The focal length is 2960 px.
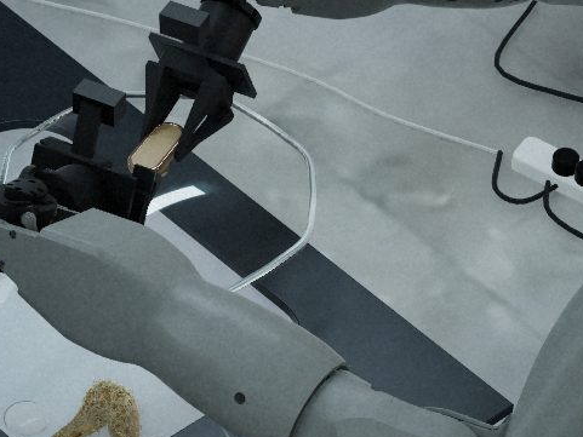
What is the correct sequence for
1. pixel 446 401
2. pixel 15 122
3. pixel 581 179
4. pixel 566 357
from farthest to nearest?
pixel 581 179
pixel 15 122
pixel 446 401
pixel 566 357

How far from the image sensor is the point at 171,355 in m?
2.445

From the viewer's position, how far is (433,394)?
9.084ft

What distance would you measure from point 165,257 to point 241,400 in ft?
0.491

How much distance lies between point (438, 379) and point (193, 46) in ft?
1.299

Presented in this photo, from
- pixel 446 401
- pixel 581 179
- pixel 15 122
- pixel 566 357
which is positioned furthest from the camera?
pixel 581 179

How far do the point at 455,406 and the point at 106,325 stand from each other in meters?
0.429

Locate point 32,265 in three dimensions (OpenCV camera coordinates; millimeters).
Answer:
(-219, 40, 2492)

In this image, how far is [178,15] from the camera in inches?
108.86

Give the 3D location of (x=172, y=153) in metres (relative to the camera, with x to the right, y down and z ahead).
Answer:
(-0.113, -0.062, 2.811)

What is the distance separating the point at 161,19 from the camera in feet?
9.088

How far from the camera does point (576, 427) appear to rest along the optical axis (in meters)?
2.349

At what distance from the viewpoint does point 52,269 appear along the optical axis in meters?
2.484

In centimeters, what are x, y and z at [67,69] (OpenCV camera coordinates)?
(-23.5, -15.6, 309.2)

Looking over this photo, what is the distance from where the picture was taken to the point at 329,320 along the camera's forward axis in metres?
2.835

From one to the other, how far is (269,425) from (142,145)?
48.3 cm

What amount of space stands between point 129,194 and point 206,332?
24.3cm

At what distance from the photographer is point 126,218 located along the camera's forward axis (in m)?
2.641

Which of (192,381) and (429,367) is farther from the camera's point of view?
(429,367)

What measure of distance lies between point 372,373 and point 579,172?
4.452ft

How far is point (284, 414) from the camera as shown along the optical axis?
7.895 feet

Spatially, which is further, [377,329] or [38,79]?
[38,79]

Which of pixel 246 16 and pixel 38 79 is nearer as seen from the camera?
pixel 246 16
